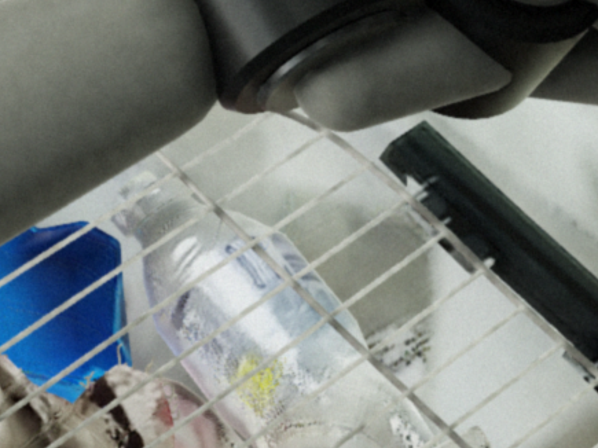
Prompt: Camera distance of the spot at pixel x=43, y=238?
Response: 228 cm

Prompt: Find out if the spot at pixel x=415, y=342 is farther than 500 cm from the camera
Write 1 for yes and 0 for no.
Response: 0

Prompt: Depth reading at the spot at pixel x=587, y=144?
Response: 222 cm

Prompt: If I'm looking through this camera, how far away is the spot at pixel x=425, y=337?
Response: 229 cm

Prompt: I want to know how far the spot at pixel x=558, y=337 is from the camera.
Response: 218 cm

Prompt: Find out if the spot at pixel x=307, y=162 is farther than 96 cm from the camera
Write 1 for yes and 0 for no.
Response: 1

